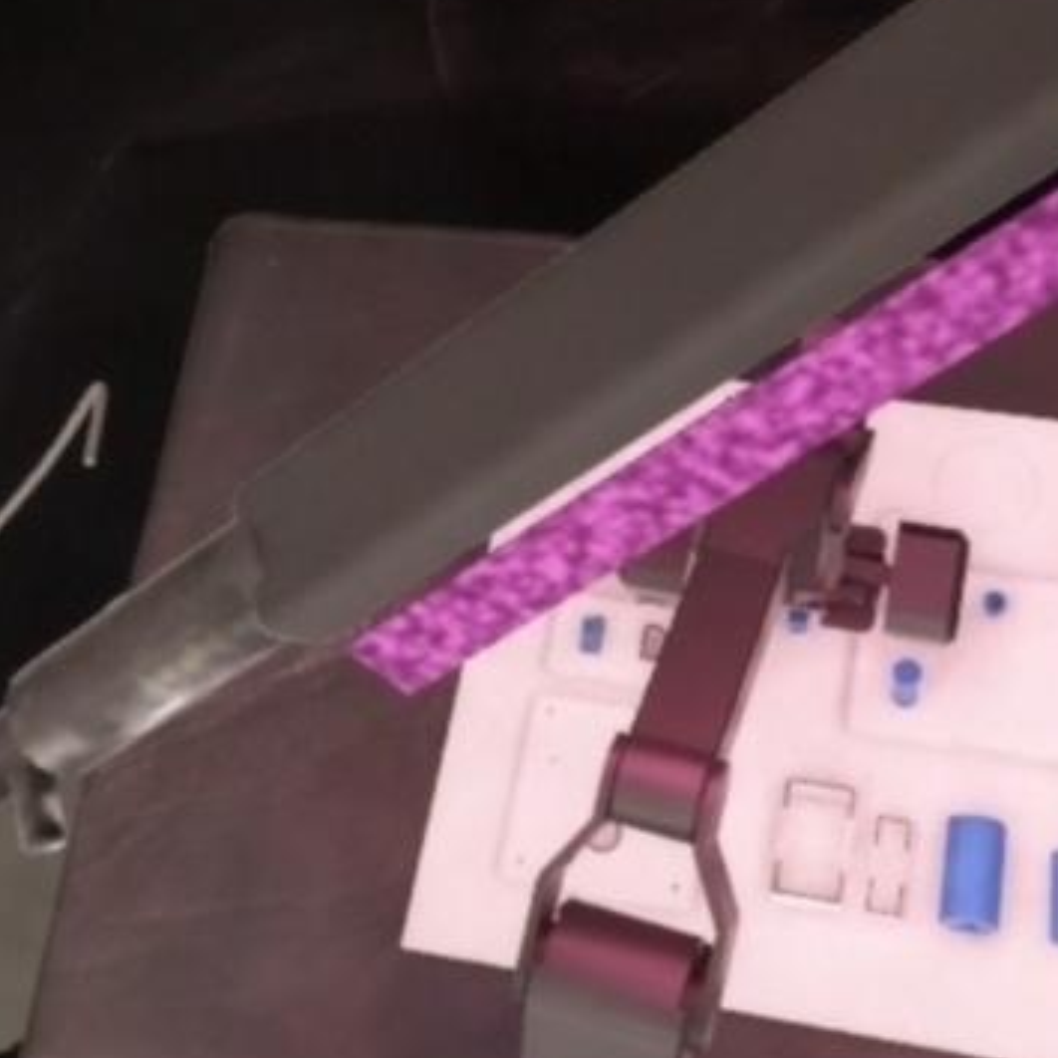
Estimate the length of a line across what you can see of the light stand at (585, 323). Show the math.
Actual size ~ 5.6 cm
Edges: (547, 266), (655, 427)
Size in pixels = sqrt((655 - 547)**2 + (427 - 266)**2) = 194 px
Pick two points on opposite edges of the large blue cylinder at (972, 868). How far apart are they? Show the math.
Actual size ~ 6.2 cm
Edges: (968, 932), (977, 816)
Size in pixels = sqrt((977 - 968)**2 + (932 - 816)**2) = 116 px
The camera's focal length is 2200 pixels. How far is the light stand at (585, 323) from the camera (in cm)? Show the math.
Distance = focal length * actual size / size in pixels = 2200 * 5.6 / 194 = 63.5 cm
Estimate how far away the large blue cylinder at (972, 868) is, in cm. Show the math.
Distance = focal length * actual size / size in pixels = 2200 * 6.2 / 116 = 117.6 cm
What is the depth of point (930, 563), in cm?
117.8
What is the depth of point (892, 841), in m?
1.245
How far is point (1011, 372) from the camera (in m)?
1.384
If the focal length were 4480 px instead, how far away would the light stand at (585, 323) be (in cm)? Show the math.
Distance = focal length * actual size / size in pixels = 4480 * 5.6 / 194 = 129.3 cm
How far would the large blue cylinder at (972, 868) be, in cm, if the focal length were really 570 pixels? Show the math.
Distance = focal length * actual size / size in pixels = 570 * 6.2 / 116 = 30.5 cm
